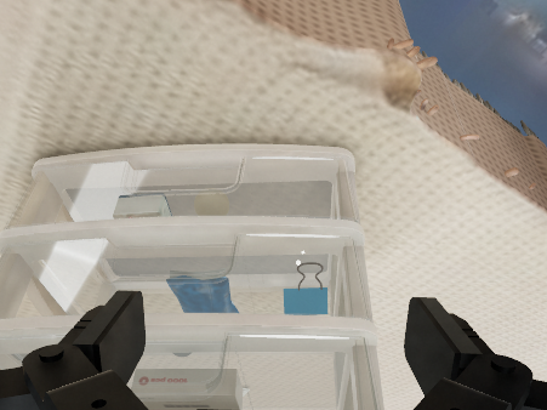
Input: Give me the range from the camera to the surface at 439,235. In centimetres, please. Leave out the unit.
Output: 35.8
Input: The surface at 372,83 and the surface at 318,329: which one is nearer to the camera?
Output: surface at 318,329
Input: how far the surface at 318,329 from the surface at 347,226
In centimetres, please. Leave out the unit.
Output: 6.6
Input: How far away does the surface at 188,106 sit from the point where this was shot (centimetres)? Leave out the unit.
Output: 27.8
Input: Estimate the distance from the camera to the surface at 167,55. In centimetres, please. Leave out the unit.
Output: 25.5
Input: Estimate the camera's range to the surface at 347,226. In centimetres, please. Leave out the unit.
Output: 24.8
